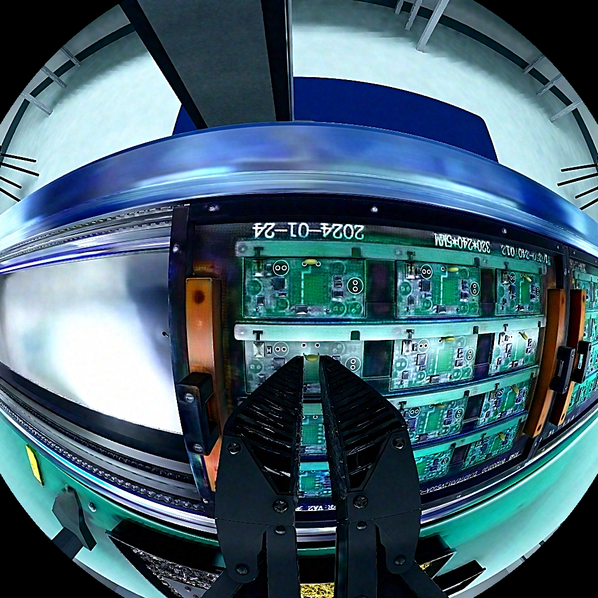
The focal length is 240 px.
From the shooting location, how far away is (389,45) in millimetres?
827

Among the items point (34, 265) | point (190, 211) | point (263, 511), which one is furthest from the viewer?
point (34, 265)

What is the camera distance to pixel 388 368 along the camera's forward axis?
0.132m

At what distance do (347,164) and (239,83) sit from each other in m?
0.209

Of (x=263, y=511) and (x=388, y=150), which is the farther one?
(x=388, y=150)

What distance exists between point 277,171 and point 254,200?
0.020 m

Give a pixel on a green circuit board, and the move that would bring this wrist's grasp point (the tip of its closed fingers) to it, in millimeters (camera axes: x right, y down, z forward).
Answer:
(424, 302), offset (68, -29, 11)

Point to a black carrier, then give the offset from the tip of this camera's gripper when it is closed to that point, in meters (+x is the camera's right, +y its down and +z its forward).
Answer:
(209, 388), offset (-0.051, 0.014, -0.009)

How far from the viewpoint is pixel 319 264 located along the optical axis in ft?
0.418

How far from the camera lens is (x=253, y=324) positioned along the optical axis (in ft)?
0.409

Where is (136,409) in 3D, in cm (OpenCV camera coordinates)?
(-21.1, 14.3, 23.5)

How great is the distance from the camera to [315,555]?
131 millimetres

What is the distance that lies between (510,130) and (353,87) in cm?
114.8

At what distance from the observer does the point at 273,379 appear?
3.75 inches

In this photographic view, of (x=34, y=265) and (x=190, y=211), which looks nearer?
(x=190, y=211)

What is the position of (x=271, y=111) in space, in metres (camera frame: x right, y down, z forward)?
(-0.037, -0.254, 0.252)

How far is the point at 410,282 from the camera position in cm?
12.8

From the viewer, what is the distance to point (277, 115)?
264 mm

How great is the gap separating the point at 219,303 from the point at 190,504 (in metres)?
0.185
